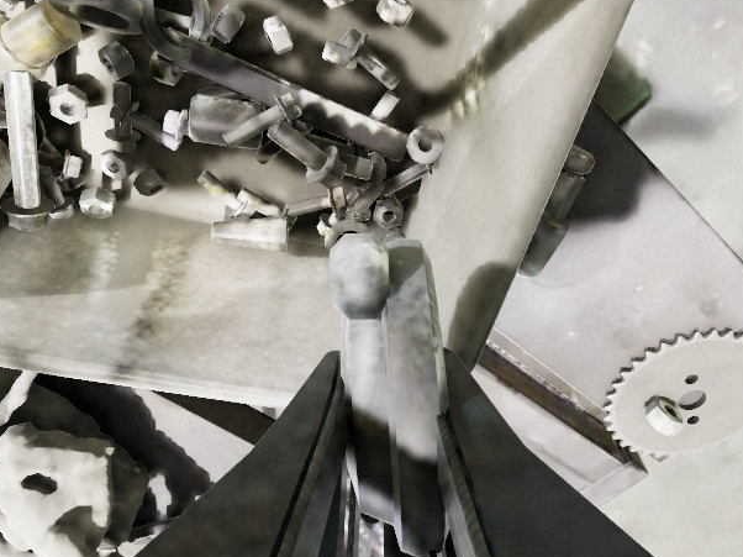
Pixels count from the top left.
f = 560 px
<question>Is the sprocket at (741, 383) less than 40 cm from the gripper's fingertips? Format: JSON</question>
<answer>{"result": true}</answer>
